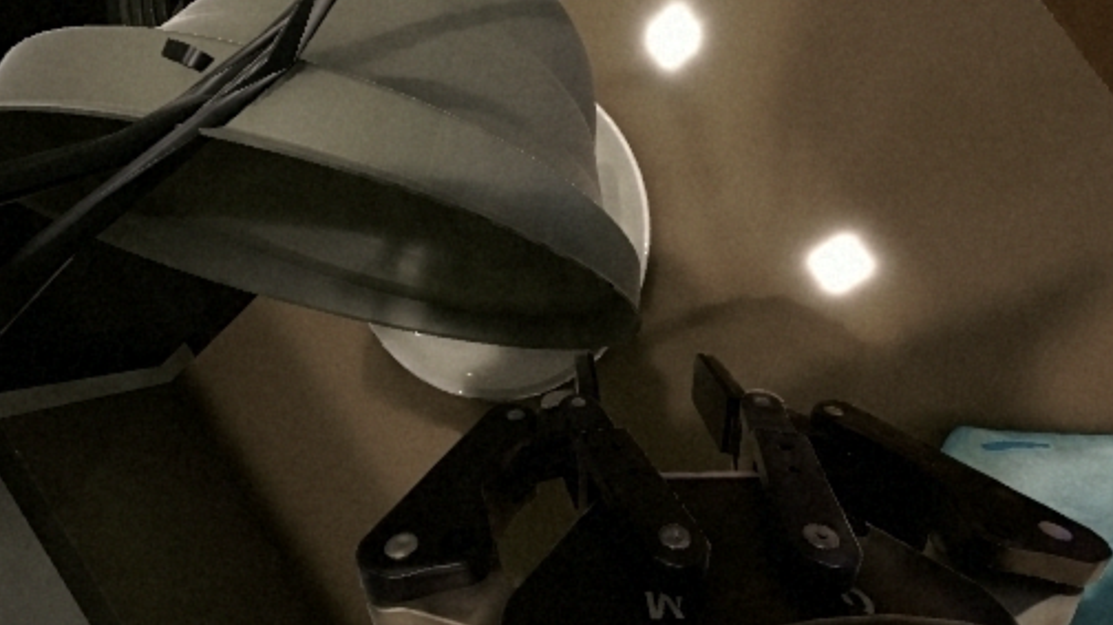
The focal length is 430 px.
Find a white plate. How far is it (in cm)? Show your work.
Position in the image: (458, 363)
Opposite edges: (481, 399), (487, 345)
Size in the image = √((487 − 481)² + (399 − 345)²) = 54 px
Physical size ≈ 3.7 cm
Distance = focal length × physical size ÷ size in the image = 430 × 3.7 ÷ 54 = 29.5 cm
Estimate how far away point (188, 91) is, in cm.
7.7
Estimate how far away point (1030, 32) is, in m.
0.21
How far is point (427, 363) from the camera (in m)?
0.29
